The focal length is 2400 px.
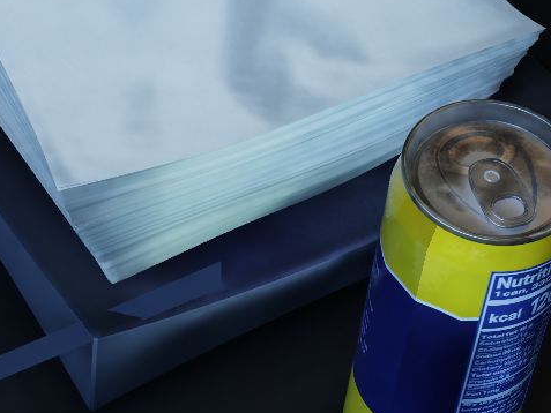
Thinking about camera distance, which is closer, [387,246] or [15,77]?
[387,246]

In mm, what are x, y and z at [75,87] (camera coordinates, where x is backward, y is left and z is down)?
(-785, 65, -39)

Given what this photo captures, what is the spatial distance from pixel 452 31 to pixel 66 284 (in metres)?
0.159

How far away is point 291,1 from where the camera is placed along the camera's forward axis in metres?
0.823

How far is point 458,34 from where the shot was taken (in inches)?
32.34

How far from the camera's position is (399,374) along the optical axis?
0.737 metres

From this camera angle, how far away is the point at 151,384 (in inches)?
31.92

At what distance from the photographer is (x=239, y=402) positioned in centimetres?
81.0

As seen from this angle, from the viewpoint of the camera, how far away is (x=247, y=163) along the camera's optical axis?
30.99 inches

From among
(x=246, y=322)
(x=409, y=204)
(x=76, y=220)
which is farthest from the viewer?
(x=246, y=322)

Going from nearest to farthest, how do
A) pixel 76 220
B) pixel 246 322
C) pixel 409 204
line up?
pixel 409 204 < pixel 76 220 < pixel 246 322

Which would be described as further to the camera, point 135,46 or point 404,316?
point 135,46

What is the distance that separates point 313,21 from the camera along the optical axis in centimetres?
82.0

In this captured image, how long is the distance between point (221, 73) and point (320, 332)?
3.93 inches

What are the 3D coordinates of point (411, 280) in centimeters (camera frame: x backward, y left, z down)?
(-70.4, -4.0, 2.2)

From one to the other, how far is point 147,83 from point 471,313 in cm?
15.1

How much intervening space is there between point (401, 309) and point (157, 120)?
0.114 metres

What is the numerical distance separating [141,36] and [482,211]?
16.4 centimetres

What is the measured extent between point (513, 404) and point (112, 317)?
0.132m

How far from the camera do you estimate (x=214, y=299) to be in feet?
2.599

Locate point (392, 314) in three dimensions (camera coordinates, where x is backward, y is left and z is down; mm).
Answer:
(-722, -35, 32)

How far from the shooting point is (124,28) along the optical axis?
80.4 cm
